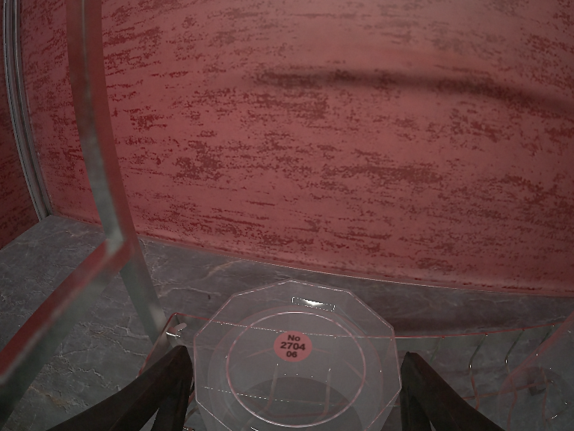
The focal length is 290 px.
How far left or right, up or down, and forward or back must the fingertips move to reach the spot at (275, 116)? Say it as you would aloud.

left by thirty millimetres, up by sixty millimetres, forward by two hundred forty-three millimetres

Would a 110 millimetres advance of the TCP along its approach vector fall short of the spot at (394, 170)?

yes

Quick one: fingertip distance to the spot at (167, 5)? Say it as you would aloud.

three hundred fifty-nine millimetres

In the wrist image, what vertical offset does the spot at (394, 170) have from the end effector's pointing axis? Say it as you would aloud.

up by twelve millimetres

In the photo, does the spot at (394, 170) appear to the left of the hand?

no

